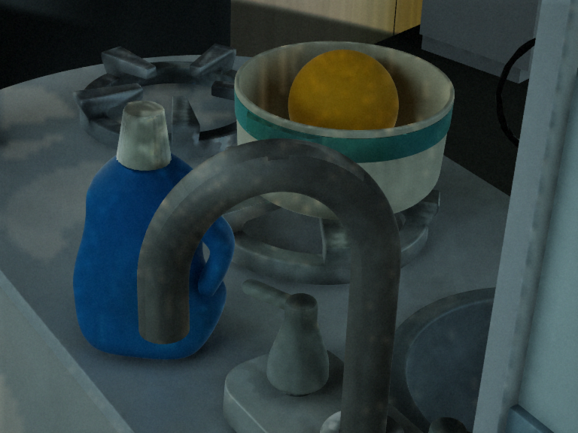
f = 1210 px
The range from the camera to pixel (80, 222) is 70.3 cm.
The distance from the camera to pixel (298, 196) comes out to 65.4 cm.
In camera coordinates, pixel (244, 104) has a depth of 65.5 cm.
Measured from the camera, the closer of pixel (378, 86) and pixel (343, 410) is pixel (343, 410).
Measured from the camera, pixel (411, 413) is 56.3 cm away.
A string stretched from pixel (244, 104) to pixel (80, 222) would measure 12.6 cm.
The camera sees pixel (409, 420) at a depth of 53.7 cm.
